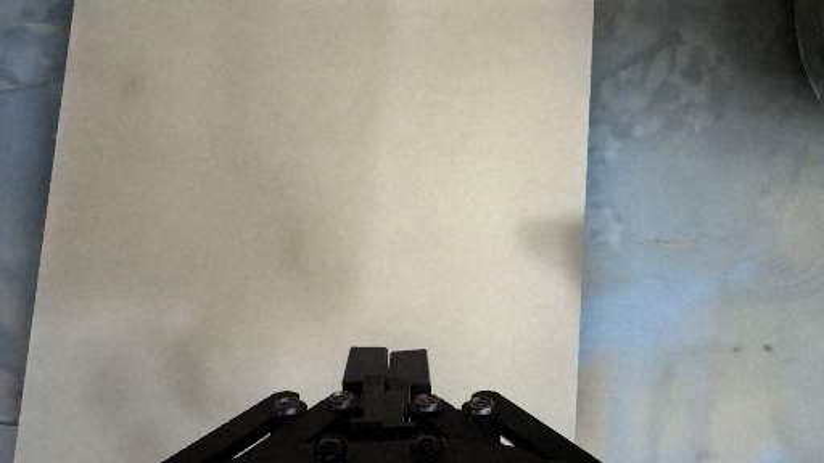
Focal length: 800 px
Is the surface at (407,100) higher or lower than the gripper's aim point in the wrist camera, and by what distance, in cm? Up 5.3 centimetres
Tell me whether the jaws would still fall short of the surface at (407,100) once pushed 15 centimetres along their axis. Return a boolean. False
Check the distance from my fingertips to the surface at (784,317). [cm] 13.8 centimetres
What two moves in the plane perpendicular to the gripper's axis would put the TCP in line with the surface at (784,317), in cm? Right 12.1 centimetres and down 1.4 centimetres
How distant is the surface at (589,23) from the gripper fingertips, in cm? 12.4 centimetres
